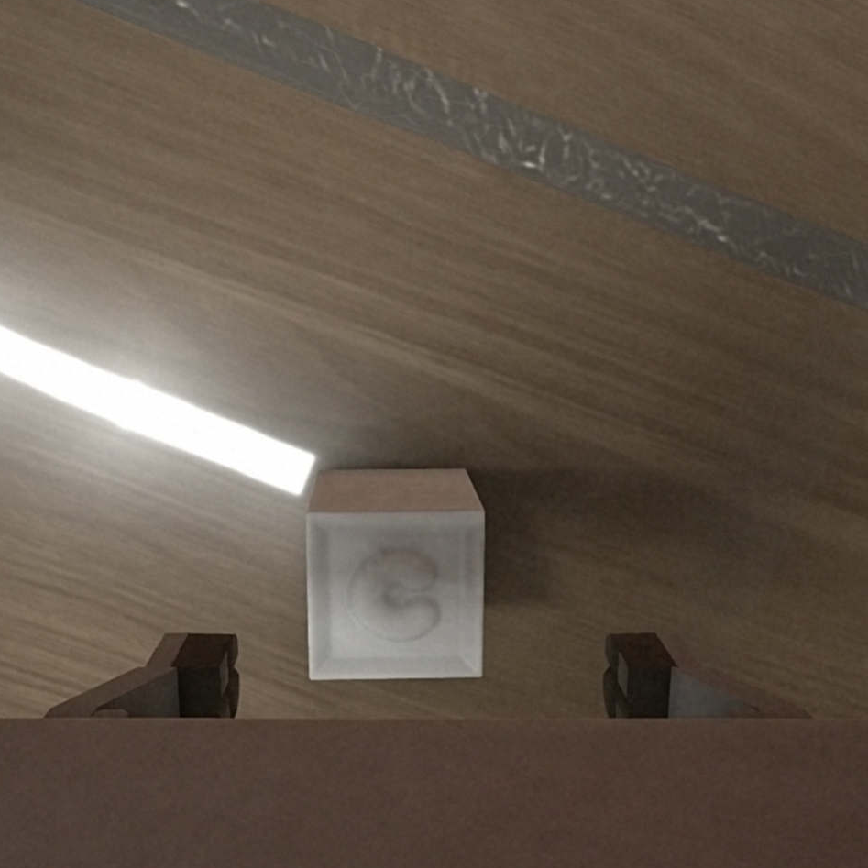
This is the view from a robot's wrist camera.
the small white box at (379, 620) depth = 24.0 cm
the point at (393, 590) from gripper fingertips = 6.2 cm
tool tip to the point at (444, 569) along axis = 6.1 cm
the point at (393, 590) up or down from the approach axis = Down
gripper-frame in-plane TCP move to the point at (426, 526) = Right 0.3 cm, up 0.9 cm
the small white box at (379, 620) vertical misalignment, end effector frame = Down 1.8 cm
